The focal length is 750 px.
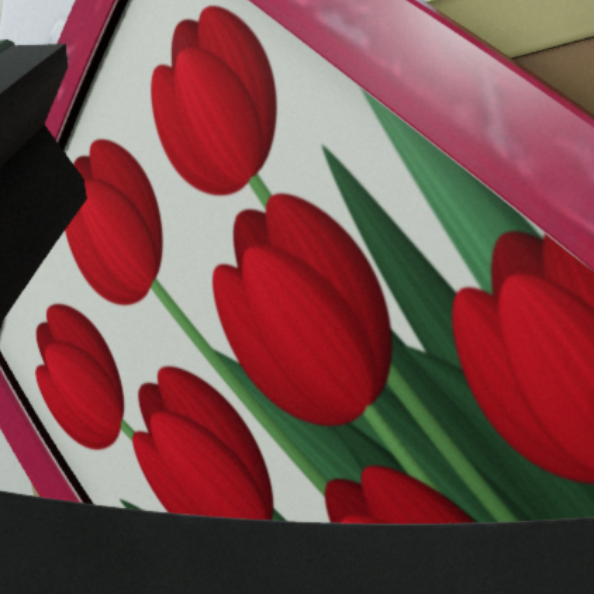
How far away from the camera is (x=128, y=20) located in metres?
0.246

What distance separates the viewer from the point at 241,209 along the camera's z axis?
21.7cm

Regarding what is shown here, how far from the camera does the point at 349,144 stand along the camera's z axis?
7.47 inches

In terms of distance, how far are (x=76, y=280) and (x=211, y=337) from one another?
7.5cm

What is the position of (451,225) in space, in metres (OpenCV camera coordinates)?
(0.036, -0.017, 0.173)

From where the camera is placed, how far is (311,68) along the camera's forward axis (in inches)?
7.70

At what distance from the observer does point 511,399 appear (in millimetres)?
168

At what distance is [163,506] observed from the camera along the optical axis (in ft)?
0.835

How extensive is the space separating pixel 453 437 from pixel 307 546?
6.27 inches

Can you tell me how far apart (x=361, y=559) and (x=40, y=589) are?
1.1cm

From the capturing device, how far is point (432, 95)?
0.547 feet

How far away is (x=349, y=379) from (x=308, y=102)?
0.075 metres

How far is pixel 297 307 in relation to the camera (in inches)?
8.11

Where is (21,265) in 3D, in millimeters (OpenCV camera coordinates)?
(-30, -3, 79)

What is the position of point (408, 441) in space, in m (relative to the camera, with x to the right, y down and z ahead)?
(0.028, 0.037, 0.187)

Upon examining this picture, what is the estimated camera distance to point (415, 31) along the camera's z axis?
0.550 ft
